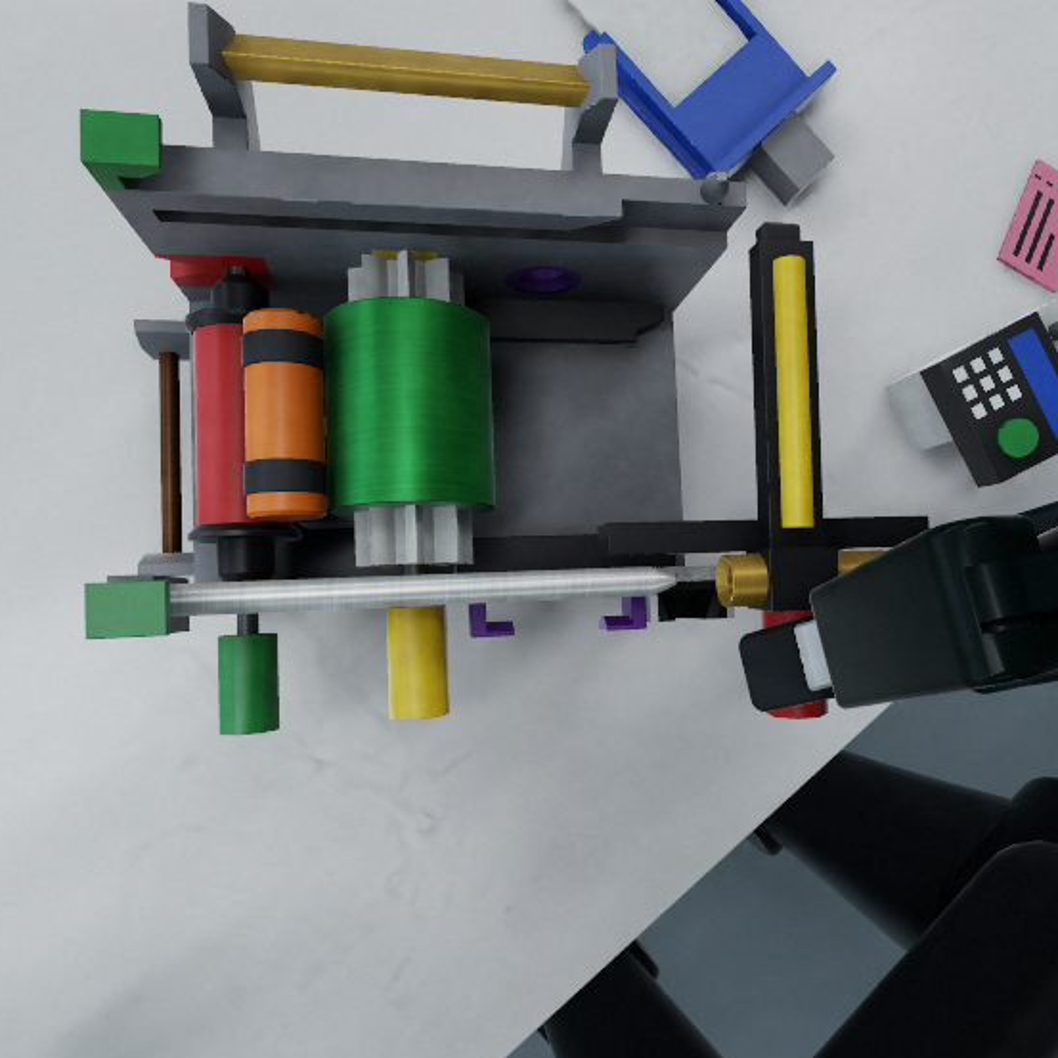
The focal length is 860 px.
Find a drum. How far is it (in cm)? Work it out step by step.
Pixel: (410, 440)
Edge pixels: (404, 249), (413, 564)
Size in pixels = sqrt((413 - 404)**2 + (564 - 249)**2) = 315 px
Real size ~ 8.8 cm
Distance from the camera = focal length * real size / size in pixels = 860 * 8.8 / 315 = 24.0 cm
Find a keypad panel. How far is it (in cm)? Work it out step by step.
Pixel: (1003, 375)
Edge pixels: (973, 340), (1034, 464)
Size in pixels = sqrt((1034 - 973)**2 + (464 - 340)**2) = 138 px
Real size ~ 5.4 cm
Distance from the camera = focal length * real size / size in pixels = 860 * 5.4 / 138 = 33.7 cm
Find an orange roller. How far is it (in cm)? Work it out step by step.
Pixel: (289, 414)
Edge pixels: (283, 308), (286, 521)
Size in pixels = sqrt((286 - 283)**2 + (521 - 308)**2) = 213 px
Real size ~ 5.8 cm
Distance from the camera = focal length * real size / size in pixels = 860 * 5.8 / 213 = 23.4 cm
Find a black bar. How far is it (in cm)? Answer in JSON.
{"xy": [785, 565], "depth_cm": 23.1}
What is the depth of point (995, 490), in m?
0.399
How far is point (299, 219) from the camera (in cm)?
22.5
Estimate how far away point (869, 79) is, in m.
0.398
